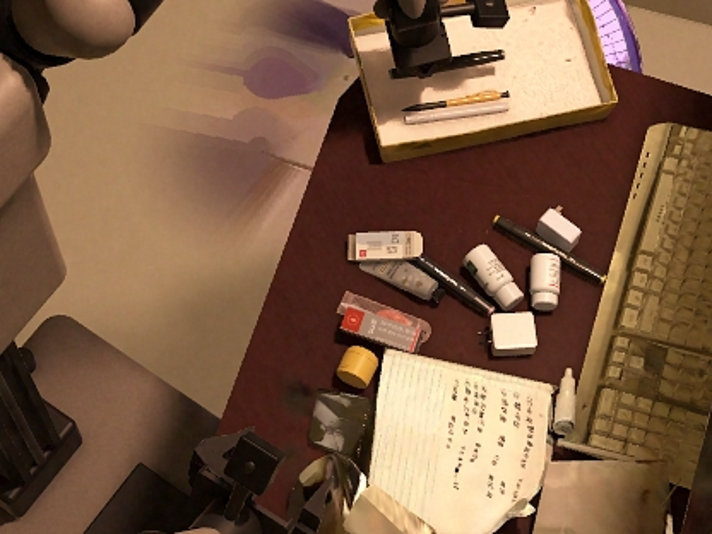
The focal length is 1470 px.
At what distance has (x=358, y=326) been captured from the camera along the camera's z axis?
1.688 metres

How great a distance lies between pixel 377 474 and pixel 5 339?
0.433 m

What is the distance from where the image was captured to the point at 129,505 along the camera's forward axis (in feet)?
7.327

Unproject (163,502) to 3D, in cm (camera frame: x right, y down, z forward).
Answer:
(-29.4, 35.9, 223.7)

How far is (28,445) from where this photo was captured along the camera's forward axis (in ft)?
6.889

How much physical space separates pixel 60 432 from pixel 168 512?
0.671ft

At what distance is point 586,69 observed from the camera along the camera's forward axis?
6.158 ft

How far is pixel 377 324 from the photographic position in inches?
66.42

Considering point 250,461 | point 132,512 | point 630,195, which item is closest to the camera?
point 250,461

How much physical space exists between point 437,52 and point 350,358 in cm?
37.5

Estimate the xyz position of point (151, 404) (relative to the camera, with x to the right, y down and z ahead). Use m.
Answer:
(-0.322, 0.217, 2.312)

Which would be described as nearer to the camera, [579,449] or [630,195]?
[579,449]

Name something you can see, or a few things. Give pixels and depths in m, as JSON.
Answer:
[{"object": "hand cream tube", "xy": [409, 274], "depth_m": 1.728}, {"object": "white lined notebook", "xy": [500, 425], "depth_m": 1.665}, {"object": "yellow jar", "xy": [361, 372], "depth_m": 1.660}, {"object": "black marker", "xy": [456, 64], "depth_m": 1.830}]

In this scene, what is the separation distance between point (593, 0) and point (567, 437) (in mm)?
808

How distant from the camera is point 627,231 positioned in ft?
5.804

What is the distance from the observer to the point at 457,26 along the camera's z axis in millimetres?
1900

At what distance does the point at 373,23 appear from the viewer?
187.1 cm

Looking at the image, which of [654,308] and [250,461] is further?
[654,308]
